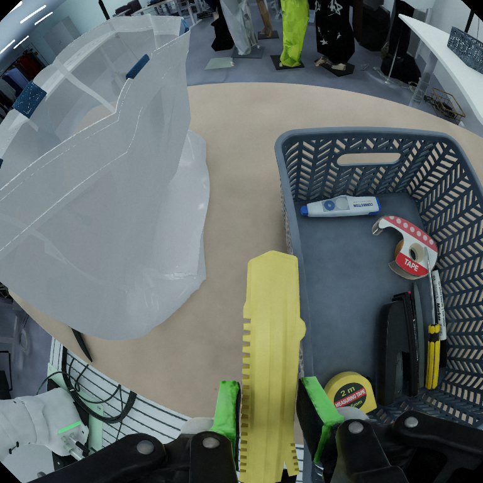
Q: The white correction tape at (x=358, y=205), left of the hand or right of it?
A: right
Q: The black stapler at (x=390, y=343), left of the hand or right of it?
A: right
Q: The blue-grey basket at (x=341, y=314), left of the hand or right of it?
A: right
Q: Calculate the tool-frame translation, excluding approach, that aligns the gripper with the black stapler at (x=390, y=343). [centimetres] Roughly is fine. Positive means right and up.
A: [15, -3]
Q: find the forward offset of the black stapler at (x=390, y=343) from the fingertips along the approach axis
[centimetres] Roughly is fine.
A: 10
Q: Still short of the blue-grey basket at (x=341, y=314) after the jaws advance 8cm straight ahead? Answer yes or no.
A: Yes.
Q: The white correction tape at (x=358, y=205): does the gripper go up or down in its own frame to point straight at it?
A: up
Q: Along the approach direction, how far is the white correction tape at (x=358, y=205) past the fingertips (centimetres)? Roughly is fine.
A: 16
